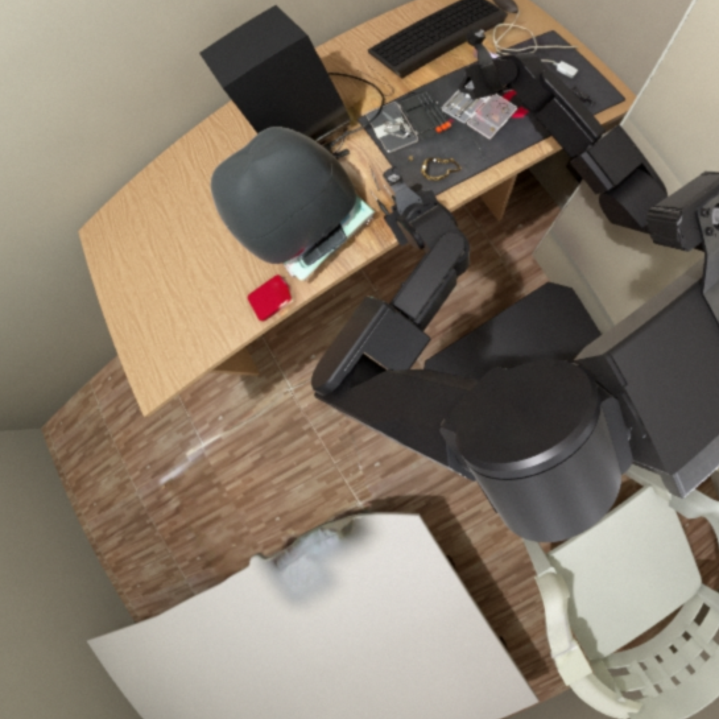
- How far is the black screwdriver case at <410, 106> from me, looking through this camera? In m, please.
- 0.820 metres
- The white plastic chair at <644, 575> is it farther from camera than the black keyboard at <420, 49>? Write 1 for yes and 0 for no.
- 1
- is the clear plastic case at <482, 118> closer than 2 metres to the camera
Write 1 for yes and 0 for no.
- 1
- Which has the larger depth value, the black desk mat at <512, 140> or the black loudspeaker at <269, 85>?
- The black desk mat
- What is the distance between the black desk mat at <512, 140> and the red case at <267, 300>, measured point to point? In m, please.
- 0.625 metres
